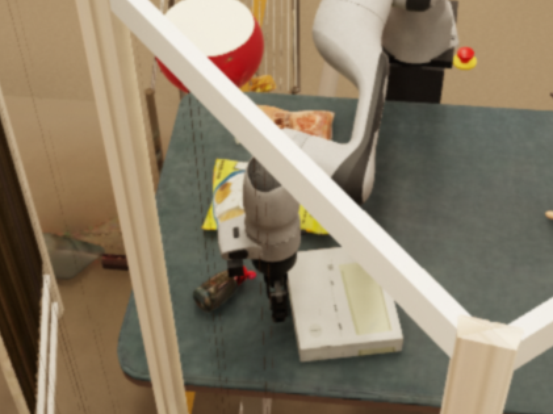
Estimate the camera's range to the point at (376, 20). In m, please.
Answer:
1.75 m
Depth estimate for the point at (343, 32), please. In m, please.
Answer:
1.73 m
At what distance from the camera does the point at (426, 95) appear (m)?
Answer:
2.41 m
